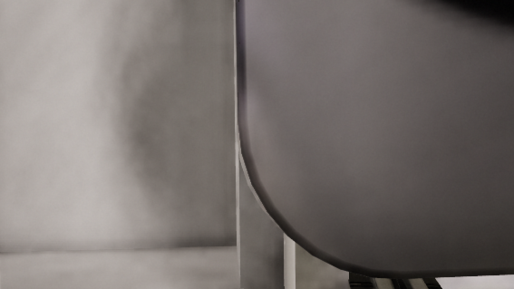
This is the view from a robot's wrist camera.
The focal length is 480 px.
Prompt: Figure out if the end effector must move up or down in its own image frame to point at the spot at pixel (120, 29).
Response: Up

Prompt: Is the separation between the spot at pixel (111, 226) and the tool tip below 400 millimetres? (yes/no)
Response: Yes

Prompt: Distance from the jaw tips to the spot at pixel (120, 29) along the approach axis?
Response: 144 millimetres

Prompt: the spot at pixel (118, 282) relative to the jaws, all three axes please
Response: 99 millimetres to the left; 11 millimetres down; 19 millimetres forward

